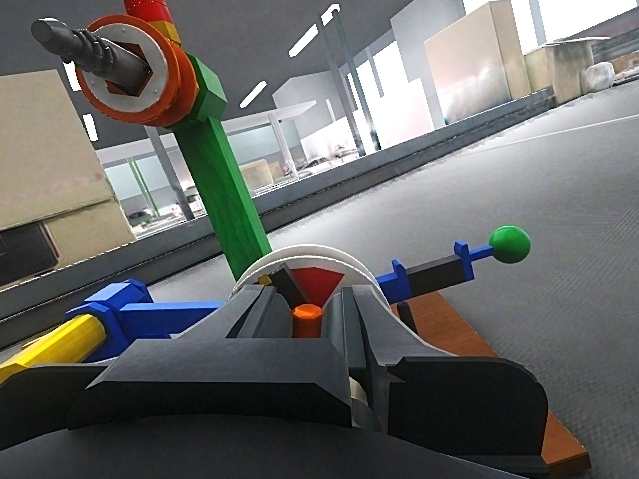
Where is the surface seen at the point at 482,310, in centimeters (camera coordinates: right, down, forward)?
(9.5, 4.1, 19.7)

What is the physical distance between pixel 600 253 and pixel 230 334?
230 mm

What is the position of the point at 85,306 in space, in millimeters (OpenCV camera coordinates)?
(-97, 28, 148)

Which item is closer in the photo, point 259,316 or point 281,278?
point 259,316

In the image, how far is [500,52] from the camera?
1.285 m

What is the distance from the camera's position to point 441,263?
0.515 feet

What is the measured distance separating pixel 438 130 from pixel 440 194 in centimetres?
57.3

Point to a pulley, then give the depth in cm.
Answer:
[158,100], 11.6 cm

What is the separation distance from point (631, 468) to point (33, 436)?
14.4 centimetres

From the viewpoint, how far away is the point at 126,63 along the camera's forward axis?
0.342 feet

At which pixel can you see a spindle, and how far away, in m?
(91, 50), 0.091 m

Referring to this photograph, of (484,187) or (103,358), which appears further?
(484,187)

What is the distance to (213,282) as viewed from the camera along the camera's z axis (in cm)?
50.3

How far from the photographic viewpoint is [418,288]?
158 mm

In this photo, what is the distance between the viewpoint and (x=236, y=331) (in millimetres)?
94

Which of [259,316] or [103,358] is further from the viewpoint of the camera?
[103,358]

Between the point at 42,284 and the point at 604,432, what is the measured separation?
2.318ft

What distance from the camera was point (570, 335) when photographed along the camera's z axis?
153 millimetres

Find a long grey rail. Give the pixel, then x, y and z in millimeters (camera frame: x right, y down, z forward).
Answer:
(95, 272), at (-380, 56, 605)

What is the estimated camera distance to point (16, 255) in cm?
59.8
